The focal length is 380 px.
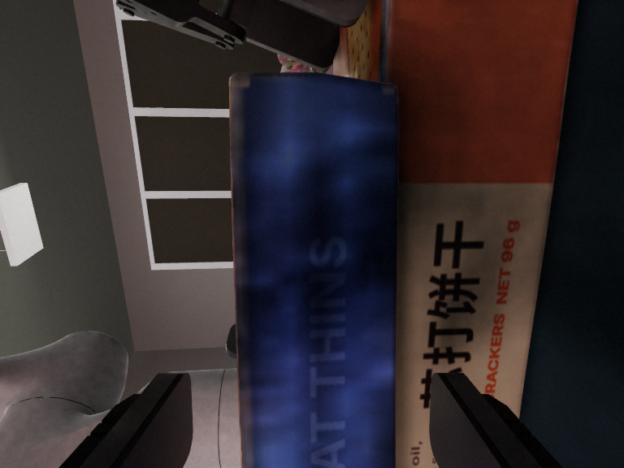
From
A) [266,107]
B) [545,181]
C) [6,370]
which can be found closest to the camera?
[266,107]

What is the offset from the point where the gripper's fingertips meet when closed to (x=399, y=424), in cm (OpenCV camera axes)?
(2.9, 1.7, 2.7)

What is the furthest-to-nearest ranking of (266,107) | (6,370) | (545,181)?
(6,370) → (545,181) → (266,107)

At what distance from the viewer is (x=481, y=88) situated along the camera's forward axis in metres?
0.10

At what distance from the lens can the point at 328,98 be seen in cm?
8.7

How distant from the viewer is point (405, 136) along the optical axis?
104 millimetres

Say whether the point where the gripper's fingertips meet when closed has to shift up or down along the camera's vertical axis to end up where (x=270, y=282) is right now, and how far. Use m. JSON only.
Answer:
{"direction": "up", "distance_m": 0.034}

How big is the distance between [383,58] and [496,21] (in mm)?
31

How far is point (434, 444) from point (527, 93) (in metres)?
0.10

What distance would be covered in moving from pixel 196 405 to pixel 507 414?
15.82 inches

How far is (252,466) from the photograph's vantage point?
0.09m

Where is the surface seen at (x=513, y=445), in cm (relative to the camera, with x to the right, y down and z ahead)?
(3.6, 3.7, 6.7)

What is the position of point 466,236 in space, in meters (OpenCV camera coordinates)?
(0.045, 0.001, 0.112)

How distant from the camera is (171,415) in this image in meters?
0.09

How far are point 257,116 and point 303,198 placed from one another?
0.068 ft

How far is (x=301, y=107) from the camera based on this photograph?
86 millimetres

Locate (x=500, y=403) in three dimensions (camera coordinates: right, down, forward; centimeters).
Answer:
(4.3, 3.9, 8.7)

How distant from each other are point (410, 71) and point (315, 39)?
0.08 m

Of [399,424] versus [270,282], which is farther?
[399,424]

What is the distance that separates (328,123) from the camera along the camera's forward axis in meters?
0.09

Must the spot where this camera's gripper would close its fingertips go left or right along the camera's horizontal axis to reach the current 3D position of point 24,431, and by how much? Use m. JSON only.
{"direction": "left", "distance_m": 0.287}

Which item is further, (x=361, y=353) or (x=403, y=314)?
(x=403, y=314)

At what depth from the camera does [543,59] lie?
103 mm

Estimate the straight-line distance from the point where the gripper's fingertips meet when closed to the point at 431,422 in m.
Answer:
0.03

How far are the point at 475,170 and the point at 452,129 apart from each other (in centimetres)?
1.4

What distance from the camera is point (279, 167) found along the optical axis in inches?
3.37

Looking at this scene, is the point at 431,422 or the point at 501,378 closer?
the point at 431,422
